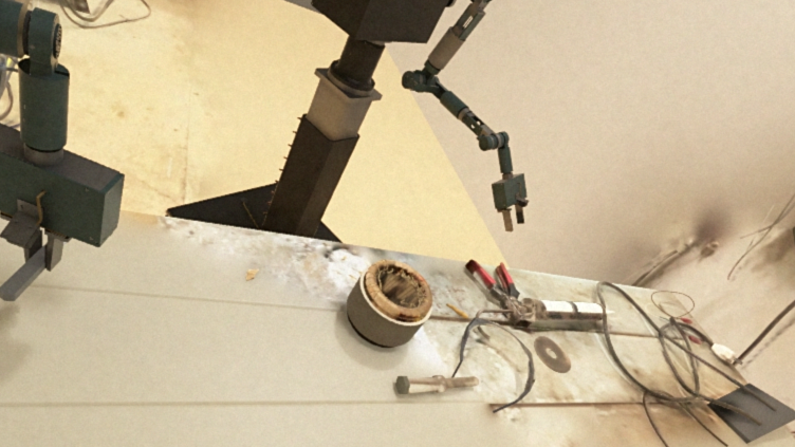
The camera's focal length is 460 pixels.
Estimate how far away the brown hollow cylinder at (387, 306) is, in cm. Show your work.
Physical span ≈ 15.7 cm
Edge pixels: (365, 340), (413, 268)
Span in the image = √((413 − 365)² + (340 − 268)²) = 87 px
Distance from the camera = focal length × physical span / span in the image = 460 × 15.7 / 87 = 83.0 cm
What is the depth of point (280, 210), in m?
1.55
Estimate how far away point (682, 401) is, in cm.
104.8
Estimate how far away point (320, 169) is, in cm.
138.5
